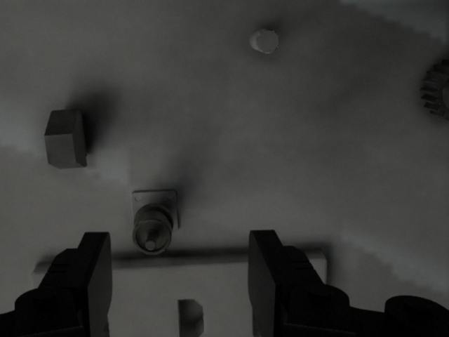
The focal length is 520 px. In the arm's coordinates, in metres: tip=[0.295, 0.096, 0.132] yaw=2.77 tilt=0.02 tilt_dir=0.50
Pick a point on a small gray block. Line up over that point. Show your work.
Small gray block: pixel (64, 133)
Where the gripper would land: (180, 203)
Offset right in the picture ≈ -0.038 m
Offset up in the picture ≈ 0.035 m
Picture right, in the arm's axes = (cos(yaw), sin(yaw)) = (cos(2.77), sin(2.77)) = (-0.932, 0.363)
Picture up, in the arm's axes = (-sin(yaw), cos(yaw)) = (-0.363, -0.932)
Move = offset right × picture right + offset up × picture up = -0.038 × (-0.932, 0.363) + 0.035 × (-0.363, -0.932) = (0.023, -0.046) m
Target = tip + move = (0.295, 0.096) + (0.023, -0.046) = (0.318, 0.050) m
Distance to move = √(0.023² + (-0.046)²) = 0.051 m
Already lined up (within 0.02 m)? 0.051 ≥ 0.02, so no
